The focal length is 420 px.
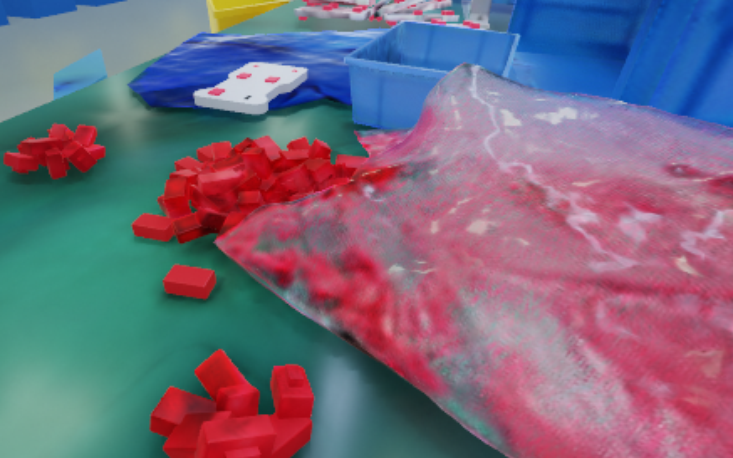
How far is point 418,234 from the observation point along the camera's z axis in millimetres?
181

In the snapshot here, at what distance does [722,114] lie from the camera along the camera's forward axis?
240 mm

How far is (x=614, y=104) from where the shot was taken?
8.21 inches

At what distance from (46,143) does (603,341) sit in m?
0.32

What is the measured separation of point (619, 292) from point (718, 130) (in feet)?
0.38

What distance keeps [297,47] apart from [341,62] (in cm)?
9.4

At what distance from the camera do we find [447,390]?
0.15 metres

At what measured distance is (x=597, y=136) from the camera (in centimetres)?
19.5

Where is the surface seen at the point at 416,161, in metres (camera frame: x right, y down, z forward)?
(0.023, -0.033, 0.201)

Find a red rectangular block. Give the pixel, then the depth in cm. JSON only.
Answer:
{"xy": [183, 274], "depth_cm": 19.2}

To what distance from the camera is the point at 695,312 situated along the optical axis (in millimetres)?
131

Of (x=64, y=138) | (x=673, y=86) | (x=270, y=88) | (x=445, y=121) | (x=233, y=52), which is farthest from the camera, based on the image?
(x=233, y=52)

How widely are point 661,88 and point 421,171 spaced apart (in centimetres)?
15.0

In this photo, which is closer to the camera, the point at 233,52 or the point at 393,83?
the point at 393,83

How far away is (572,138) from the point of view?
0.640 feet

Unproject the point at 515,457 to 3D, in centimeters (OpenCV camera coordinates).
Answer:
(4.5, 7.0, 14.1)

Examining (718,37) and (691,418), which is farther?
(718,37)

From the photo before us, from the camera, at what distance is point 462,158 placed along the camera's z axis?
0.632 ft
